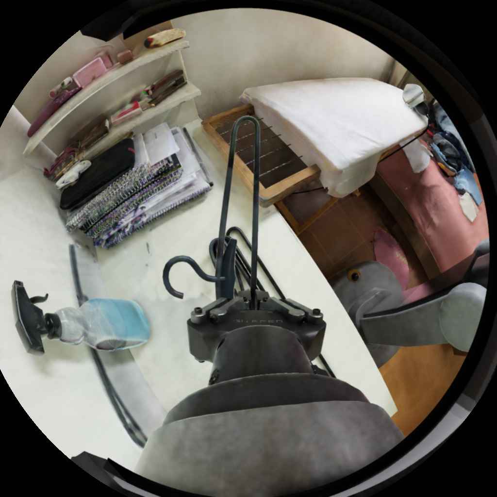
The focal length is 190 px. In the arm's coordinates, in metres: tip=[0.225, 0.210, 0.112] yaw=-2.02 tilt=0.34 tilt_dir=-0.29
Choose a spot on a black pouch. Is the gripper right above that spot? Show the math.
Black pouch: at (92, 181)
Spot straight below the gripper: (252, 293)
Error right in the image ≈ -0.309 m
Error up in the image ≈ 0.178 m
Image right, in the arm's axes = (cos(yaw), sin(yaw)) = (cos(-2.02), sin(-2.02)) = (-0.434, -0.901)
Image up, in the arm's axes = (-sin(yaw), cos(yaw)) = (0.901, -0.434)
Move = error right * image right + error up * image up = -0.309 * (-0.434, -0.901) + 0.178 * (0.901, -0.434) = (0.294, 0.201) m
Target = tip + move = (0.225, 0.210) + (0.294, 0.201) = (0.519, 0.411) m
Distance to move = sqrt(0.294^2 + 0.201^2) = 0.356 m
Lined up (within 0.02 m)? 0.356 >= 0.02, so no
